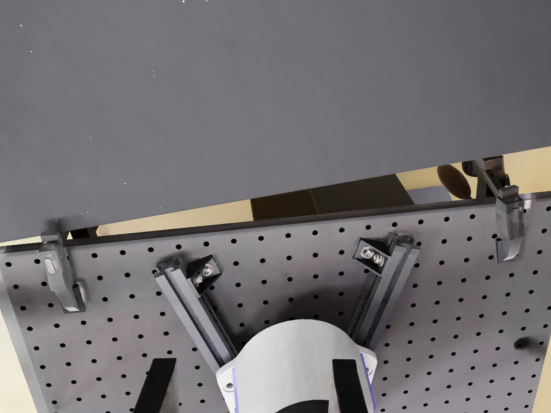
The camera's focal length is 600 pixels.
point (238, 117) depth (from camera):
589 mm
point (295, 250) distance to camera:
671 mm
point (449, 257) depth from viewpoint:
701 mm
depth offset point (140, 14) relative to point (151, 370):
357 mm
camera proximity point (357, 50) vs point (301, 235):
point (357, 50)
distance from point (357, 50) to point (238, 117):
131 mm
